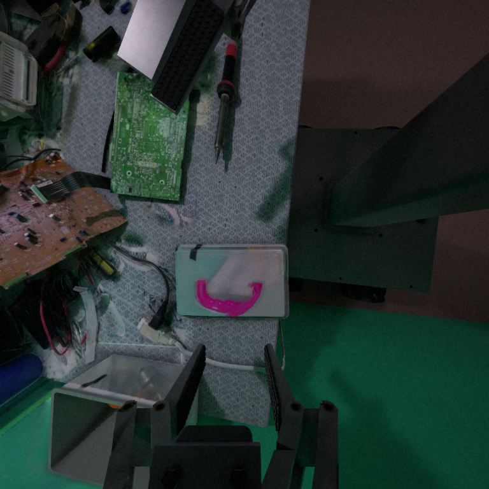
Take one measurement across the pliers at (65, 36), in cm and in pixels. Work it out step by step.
Real size ≈ 13.1 cm
Edge pixels: (44, 82), (78, 9)
Size in the image = √((78 − 44)² + (82 − 9)²) = 81 px
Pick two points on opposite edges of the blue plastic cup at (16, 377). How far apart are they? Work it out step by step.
Real size ≈ 5.4 cm
Edge pixels: (5, 362), (24, 388)
Size in the image = √((24 − 5)² + (388 − 362)²) = 32 px
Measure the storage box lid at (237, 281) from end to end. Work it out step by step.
Real size ≈ 16.7 cm
Edge pixels: (175, 281), (288, 281)
Size in the image = 288 − 175 = 113 px
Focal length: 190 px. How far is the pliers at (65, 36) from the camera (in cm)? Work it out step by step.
Distance = focal length × real size ÷ size in the image = 190 × 13.1 ÷ 81 = 30.7 cm
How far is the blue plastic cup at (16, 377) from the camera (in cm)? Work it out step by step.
Distance = focal length × real size ÷ size in the image = 190 × 5.4 ÷ 32 = 32.1 cm
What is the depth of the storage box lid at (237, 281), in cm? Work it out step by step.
Distance = focal length × real size ÷ size in the image = 190 × 16.7 ÷ 113 = 28.1 cm
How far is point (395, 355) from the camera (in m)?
0.554
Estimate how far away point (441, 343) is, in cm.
64.8
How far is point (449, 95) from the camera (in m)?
0.233
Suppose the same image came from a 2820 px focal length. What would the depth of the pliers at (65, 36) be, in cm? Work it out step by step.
Distance = focal length × real size ÷ size in the image = 2820 × 13.1 ÷ 81 = 456.1 cm
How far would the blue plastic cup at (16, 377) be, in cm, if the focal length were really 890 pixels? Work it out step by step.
Distance = focal length × real size ÷ size in the image = 890 × 5.4 ÷ 32 = 150.2 cm
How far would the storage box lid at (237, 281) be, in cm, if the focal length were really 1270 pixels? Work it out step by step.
Distance = focal length × real size ÷ size in the image = 1270 × 16.7 ÷ 113 = 187.7 cm
